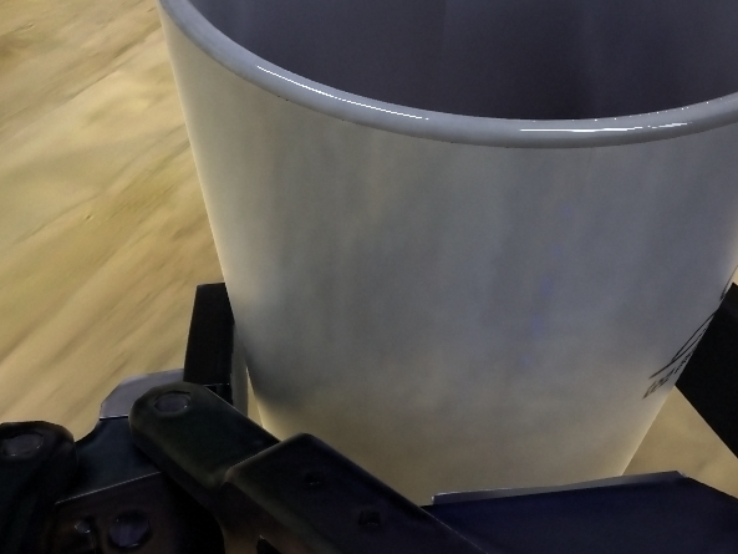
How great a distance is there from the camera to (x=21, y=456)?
10.6 centimetres

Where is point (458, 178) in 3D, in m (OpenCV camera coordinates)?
(0.008, -0.009, 0.082)

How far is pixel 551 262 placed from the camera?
9.0cm

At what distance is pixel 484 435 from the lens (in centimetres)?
11.7

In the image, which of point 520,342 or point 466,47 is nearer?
point 520,342

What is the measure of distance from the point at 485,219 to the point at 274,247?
28mm

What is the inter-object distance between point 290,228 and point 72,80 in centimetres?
25.3

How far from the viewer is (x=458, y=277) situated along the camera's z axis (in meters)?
0.09

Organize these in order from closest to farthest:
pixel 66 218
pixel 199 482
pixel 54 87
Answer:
pixel 199 482, pixel 66 218, pixel 54 87

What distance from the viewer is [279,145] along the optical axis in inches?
3.47

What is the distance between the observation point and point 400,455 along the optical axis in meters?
0.12

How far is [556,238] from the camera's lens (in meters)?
0.09

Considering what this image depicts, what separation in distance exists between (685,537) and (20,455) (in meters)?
0.08

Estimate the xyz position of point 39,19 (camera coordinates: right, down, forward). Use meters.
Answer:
(-0.132, -0.103, 0.346)

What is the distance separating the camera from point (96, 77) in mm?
321

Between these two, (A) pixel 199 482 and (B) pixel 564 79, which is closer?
(A) pixel 199 482

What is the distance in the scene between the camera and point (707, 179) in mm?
86

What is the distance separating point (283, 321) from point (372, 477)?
2.8cm

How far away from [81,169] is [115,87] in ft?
0.15

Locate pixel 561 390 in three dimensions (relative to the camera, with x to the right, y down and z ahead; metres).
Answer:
(0.024, 0.014, 0.110)

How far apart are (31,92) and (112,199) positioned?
0.225 ft

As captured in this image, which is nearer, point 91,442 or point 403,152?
point 403,152

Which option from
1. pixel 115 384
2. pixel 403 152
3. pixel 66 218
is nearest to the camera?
pixel 403 152
